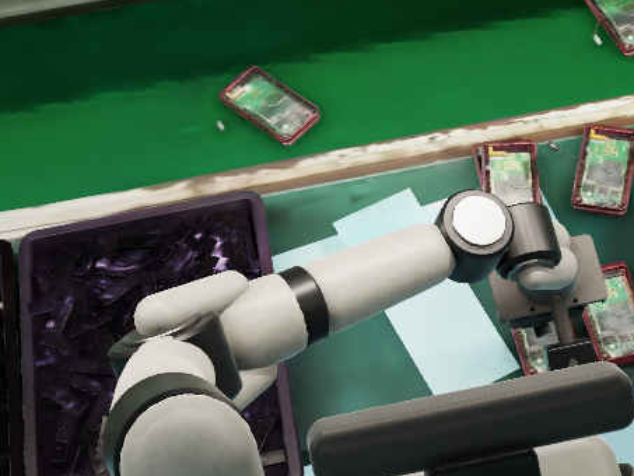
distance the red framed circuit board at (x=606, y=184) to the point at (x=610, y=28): 0.23 meters
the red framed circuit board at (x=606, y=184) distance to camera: 1.75 meters
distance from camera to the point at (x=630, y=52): 1.87 meters
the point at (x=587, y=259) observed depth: 1.54 meters
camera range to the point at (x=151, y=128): 1.88 meters
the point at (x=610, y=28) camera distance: 1.88 meters
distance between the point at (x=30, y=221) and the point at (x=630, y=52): 0.69 meters
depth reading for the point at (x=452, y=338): 1.67 meters
